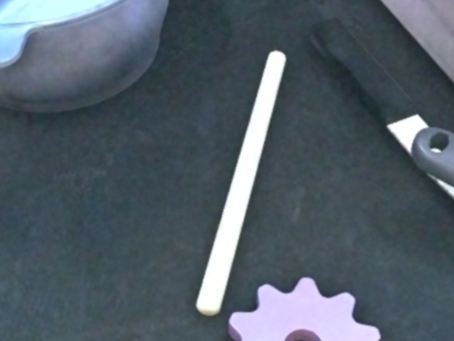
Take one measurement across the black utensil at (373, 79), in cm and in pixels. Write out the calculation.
Physical size: about 1.8 cm
Opposite edges: (355, 95), (384, 70)
Apparent size = sqrt((384 - 355)^2 + (95 - 70)^2) = 38 px
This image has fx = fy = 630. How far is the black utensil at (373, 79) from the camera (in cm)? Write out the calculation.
Depth = focal length * physical size / apparent size = 630 * 1.8 / 38 = 29.8 cm
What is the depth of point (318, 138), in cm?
28.4
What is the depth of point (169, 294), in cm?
23.4
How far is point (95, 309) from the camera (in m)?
0.23
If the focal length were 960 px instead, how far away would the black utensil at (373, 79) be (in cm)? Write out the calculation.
Depth = focal length * physical size / apparent size = 960 * 1.8 / 38 = 45.5 cm
